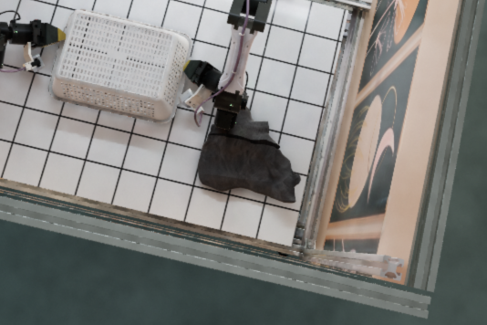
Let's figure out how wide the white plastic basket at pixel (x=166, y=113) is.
about 0.36 m

